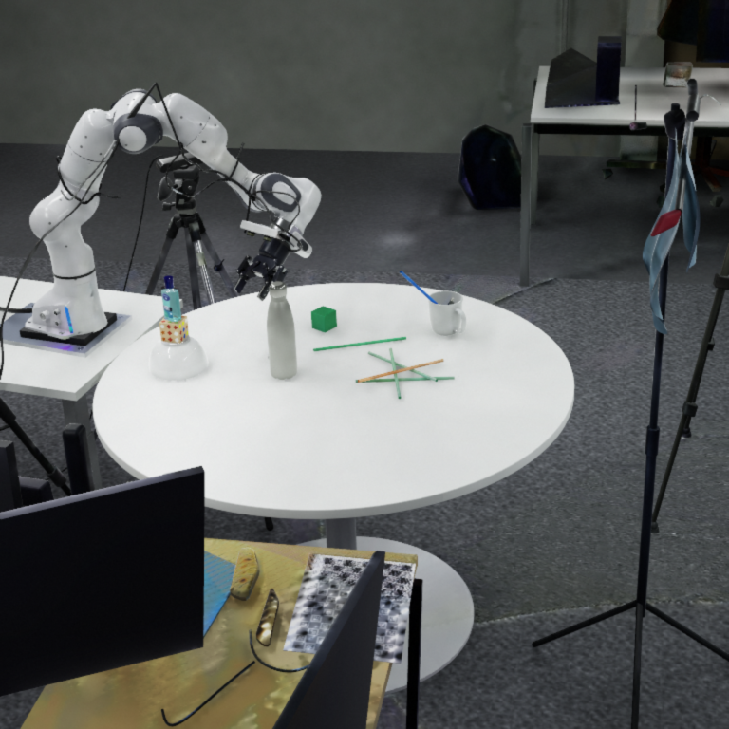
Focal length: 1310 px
Estimate how far from the lens the green block @ column 321, row 321 is. No need to be exact. 3.5 m
Estimate the distance between the camera and the white bowl @ column 165, row 354. No need to be exact. 3.3 m
Camera distance of the spot at column 383, row 676? No need to be exact. 2.3 m
Has the turquoise bottle @ column 169, row 296 got more than 7 m of space between it and the camera? Write 1 for yes and 0 for no. 0
Distance from camera: which is greater, the patterned cube @ column 176, row 330 or the spot at column 196, row 160? the spot at column 196, row 160
Guess how far the white cup @ column 450, row 320 is from the lens. No need to be exact. 3.5 m
Is the spot at column 199, row 695 or the grey bottle @ column 276, row 346 the nearer one? the spot at column 199, row 695
